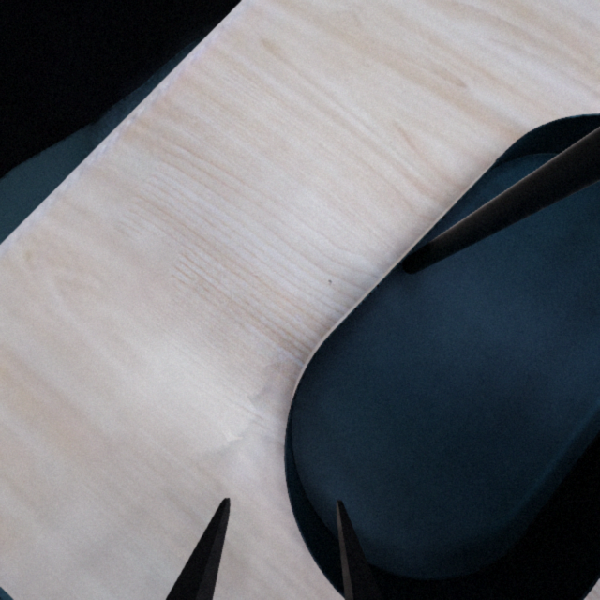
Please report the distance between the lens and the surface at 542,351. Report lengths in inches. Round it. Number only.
6
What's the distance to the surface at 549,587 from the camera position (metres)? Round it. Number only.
0.11
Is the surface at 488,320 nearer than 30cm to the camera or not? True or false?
True.
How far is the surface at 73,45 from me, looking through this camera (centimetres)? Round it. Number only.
73
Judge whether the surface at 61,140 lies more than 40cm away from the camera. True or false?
True.
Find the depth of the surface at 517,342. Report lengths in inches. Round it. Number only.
6
